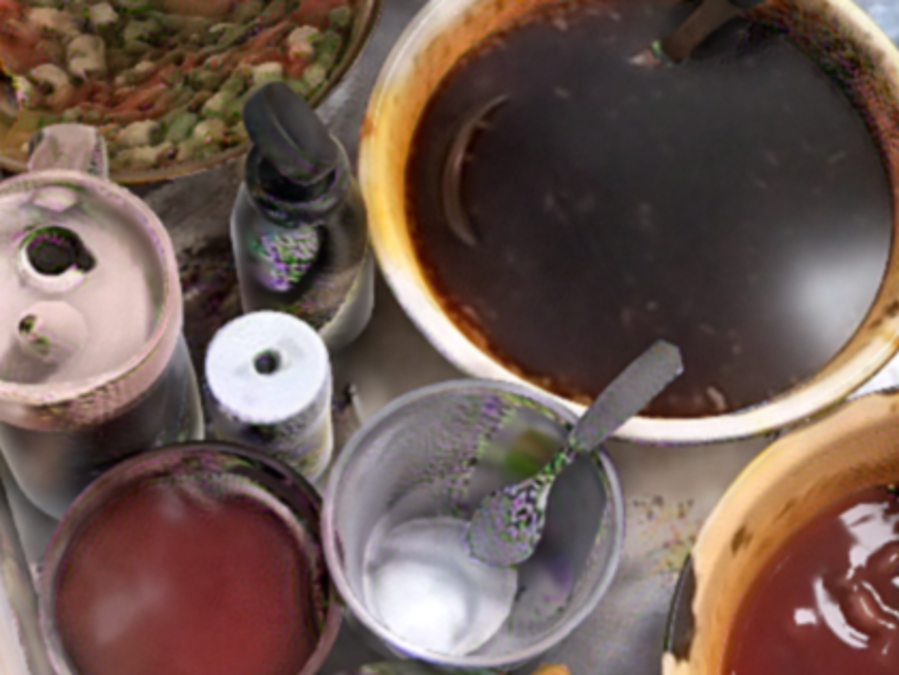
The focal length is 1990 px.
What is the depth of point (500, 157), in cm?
79.2
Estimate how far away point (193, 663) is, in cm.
68.5
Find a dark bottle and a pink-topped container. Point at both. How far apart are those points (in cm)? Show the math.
Dark bottle: at (317, 195), depth ≈ 71.0 cm
Pink-topped container: at (92, 353), depth ≈ 65.5 cm
Offset across the image ≈ 8.6 cm
Depth offset = 71.0 - 65.5 = 5.5 cm
Total distance = √(offset across the image² + depth offset²) = √(8.6² + 5.5²) = 10.2 cm
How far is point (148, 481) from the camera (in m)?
0.701
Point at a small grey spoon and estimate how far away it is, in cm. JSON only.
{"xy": [494, 528], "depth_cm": 74.9}
